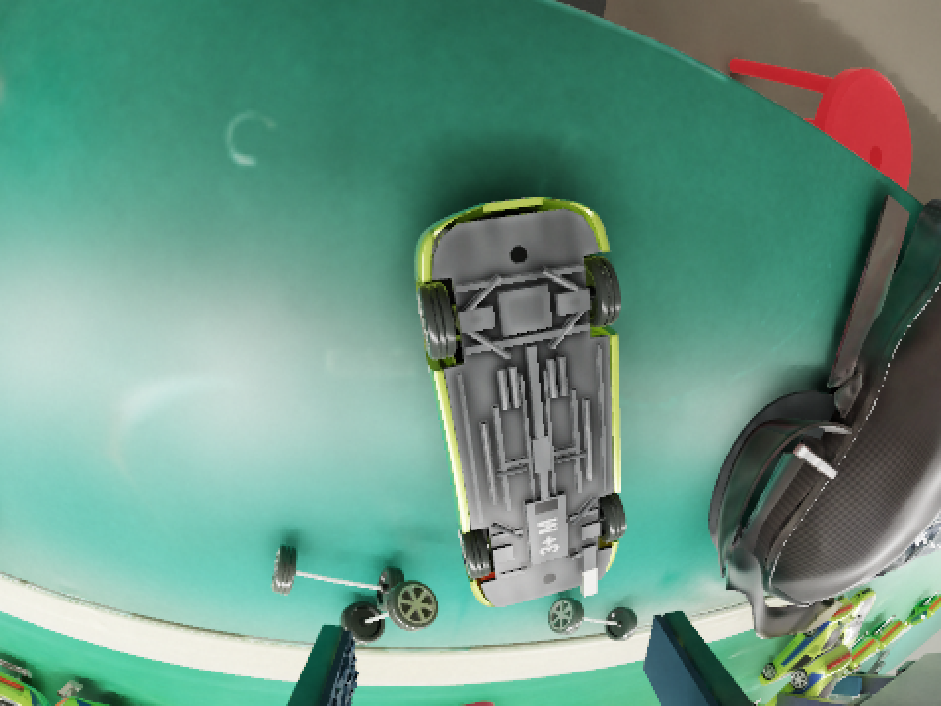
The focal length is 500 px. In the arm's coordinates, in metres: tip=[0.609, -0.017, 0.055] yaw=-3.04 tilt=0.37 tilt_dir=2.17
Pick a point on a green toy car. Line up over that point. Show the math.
Green toy car: pixel (511, 458)
Where the gripper would land: (478, 563)
Error right in the picture ≈ 0.012 m
Error up in the picture ≈ 0.034 m
Picture right, in the arm's axes = (cos(yaw), sin(yaw)) = (cos(-3.04), sin(-3.04)) = (-0.995, -0.101)
Picture up, in the arm's axes = (-sin(yaw), cos(yaw)) = (0.101, -0.995)
Move = error right × picture right + error up × picture up = 0.012 × (-0.995, -0.101) + 0.034 × (0.101, -0.995) = (-0.009, -0.035) m
Target = tip + move = (0.609, -0.017) + (-0.009, -0.035) = (0.600, -0.052) m
Distance to move = √((-0.009)² + (-0.035)²) = 0.036 m
Lined up already (within 0.02 m)? 0.036 ≥ 0.02, so no
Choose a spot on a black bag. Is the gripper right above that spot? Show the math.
Black bag: pixel (900, 409)
Where the gripper would land: (478, 563)
Error right in the picture ≈ 0.226 m
Error up in the picture ≈ 0.013 m
Picture right, in the arm's axes = (cos(yaw), sin(yaw)) = (cos(-3.04), sin(-3.04)) = (-0.995, -0.101)
Picture up, in the arm's axes = (-sin(yaw), cos(yaw)) = (0.101, -0.995)
Move = error right × picture right + error up × picture up = 0.226 × (-0.995, -0.101) + 0.013 × (0.101, -0.995) = (-0.224, -0.036) m
Target = tip + move = (0.609, -0.017) + (-0.224, -0.036) = (0.385, -0.053) m
Distance to move = √((-0.224)² + (-0.036)²) = 0.227 m
Lined up (within 0.02 m)? 0.227 ≥ 0.02, so no
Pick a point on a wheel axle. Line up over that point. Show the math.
Wheel axle: pixel (618, 630)
Where the gripper would land: (478, 563)
Error right in the picture ≈ 0.093 m
Error up in the picture ≈ -0.125 m
Picture right, in the arm's axes = (cos(yaw), sin(yaw)) = (cos(-3.04), sin(-3.04)) = (-0.995, -0.101)
Picture up, in the arm's axes = (-sin(yaw), cos(yaw)) = (0.101, -0.995)
Move = error right × picture right + error up × picture up = 0.093 × (-0.995, -0.101) + (-0.125) × (0.101, -0.995) = (-0.105, 0.115) m
Target = tip + move = (0.609, -0.017) + (-0.105, 0.115) = (0.504, 0.098) m
Distance to move = √((-0.105)² + 0.115²) = 0.156 m
Lined up already (within 0.02 m)? 0.156 ≥ 0.02, so no
